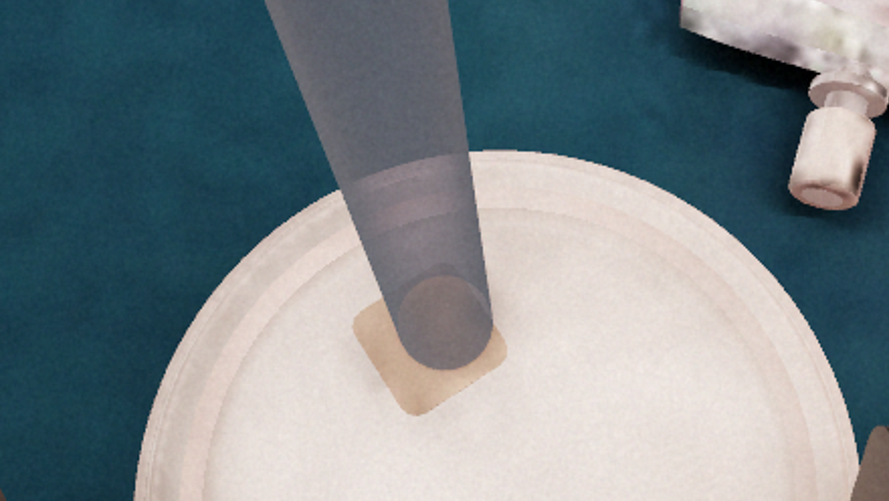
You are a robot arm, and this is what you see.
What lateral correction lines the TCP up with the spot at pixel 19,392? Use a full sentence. The lateral move that lines the hand up with the spot at pixel 19,392 is 10.1 centimetres left.
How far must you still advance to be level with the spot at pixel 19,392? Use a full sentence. The approach depth from the fingertips to the spot at pixel 19,392 is about 10.1 centimetres.
